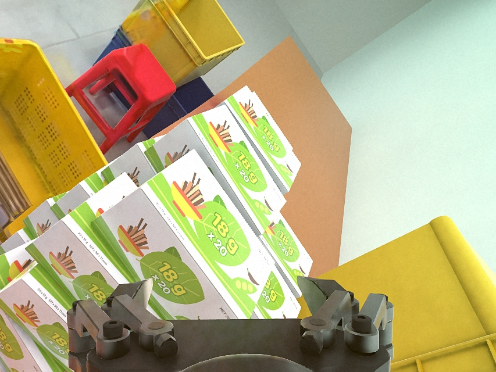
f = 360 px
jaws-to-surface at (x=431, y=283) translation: 318 mm to the right, 101 mm down, 299 mm forward.
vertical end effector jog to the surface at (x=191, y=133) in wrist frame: 104 mm up.
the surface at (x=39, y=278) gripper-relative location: 165 mm to the left, 31 mm down, 106 mm forward.
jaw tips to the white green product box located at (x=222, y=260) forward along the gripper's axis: 75 mm.
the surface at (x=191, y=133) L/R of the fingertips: Left.
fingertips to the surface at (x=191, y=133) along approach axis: 141 mm.
